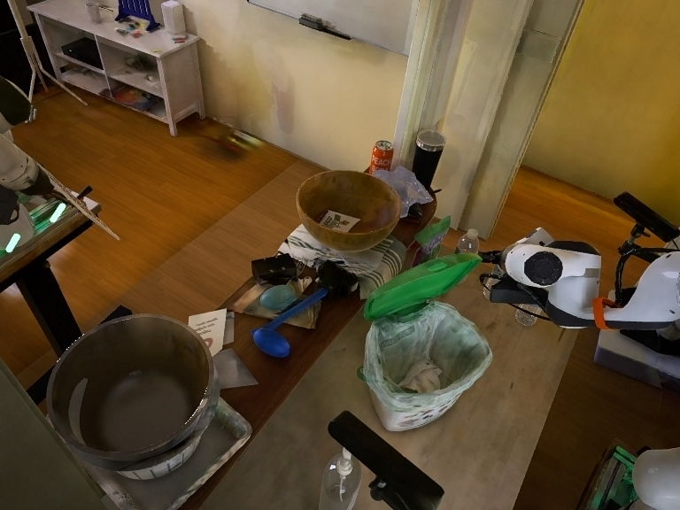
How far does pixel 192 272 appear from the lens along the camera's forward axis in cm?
268.0

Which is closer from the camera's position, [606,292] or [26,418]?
[26,418]

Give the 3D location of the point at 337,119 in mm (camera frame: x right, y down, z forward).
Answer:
(-14, -841, 3101)

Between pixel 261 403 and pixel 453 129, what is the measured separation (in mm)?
2077

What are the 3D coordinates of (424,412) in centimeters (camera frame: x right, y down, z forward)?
(19.0, 35.3, 112.4)

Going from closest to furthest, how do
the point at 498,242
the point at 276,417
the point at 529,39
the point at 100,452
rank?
the point at 100,452
the point at 276,417
the point at 529,39
the point at 498,242

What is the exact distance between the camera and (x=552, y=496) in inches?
78.57

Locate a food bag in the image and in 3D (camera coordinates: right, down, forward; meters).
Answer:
(434, 239), at (0.271, -0.045, 1.439)

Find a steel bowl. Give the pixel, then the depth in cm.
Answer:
(158, 368), 98.2 cm

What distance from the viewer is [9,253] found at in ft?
5.225

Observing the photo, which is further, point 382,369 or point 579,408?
point 579,408

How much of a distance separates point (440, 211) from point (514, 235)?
0.481 meters

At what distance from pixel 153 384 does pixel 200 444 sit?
5.84 inches

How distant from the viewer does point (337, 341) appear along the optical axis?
1.365 metres

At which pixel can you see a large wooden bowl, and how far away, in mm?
[363,220], 1447 mm

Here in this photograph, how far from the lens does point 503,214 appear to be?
3.211 m

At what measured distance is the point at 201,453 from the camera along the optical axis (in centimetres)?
96.1

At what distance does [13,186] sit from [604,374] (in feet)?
8.186

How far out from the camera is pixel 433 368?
1251 millimetres

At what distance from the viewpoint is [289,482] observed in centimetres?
109.6

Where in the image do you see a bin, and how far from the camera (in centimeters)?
[431,279], 111.5 centimeters
